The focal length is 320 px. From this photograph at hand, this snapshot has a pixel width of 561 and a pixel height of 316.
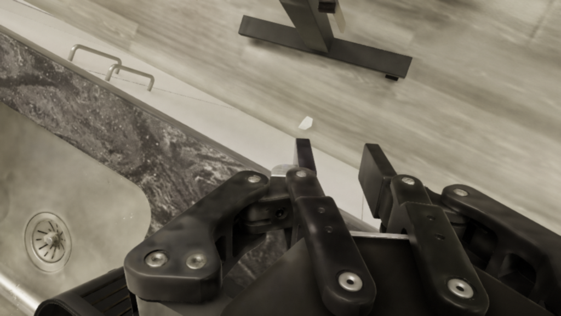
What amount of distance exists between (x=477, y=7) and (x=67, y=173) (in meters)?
1.250

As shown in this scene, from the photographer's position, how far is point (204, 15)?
1.307 m

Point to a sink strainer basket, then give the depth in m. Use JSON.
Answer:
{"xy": [43, 249], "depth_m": 0.637}

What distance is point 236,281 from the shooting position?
1.188ft

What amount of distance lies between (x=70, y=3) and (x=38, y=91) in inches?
54.24

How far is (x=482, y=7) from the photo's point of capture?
1.055 metres

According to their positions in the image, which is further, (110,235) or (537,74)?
(537,74)

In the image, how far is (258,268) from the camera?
35.4 cm

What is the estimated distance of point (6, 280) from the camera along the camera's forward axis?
2.081 ft

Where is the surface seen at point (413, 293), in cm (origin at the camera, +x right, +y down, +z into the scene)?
(3.3, 3.4, 8.0)

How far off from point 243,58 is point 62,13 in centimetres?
92.8

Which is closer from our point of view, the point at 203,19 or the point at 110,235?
the point at 110,235

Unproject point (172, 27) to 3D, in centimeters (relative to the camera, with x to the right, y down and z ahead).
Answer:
(-44.9, -54.2, 134.6)

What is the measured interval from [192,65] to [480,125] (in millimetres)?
1093

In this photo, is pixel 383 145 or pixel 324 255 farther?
pixel 383 145

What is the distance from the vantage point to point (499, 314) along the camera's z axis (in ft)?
0.249

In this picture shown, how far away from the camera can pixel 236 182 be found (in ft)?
0.381

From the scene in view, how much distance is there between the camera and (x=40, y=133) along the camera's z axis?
1.994 ft
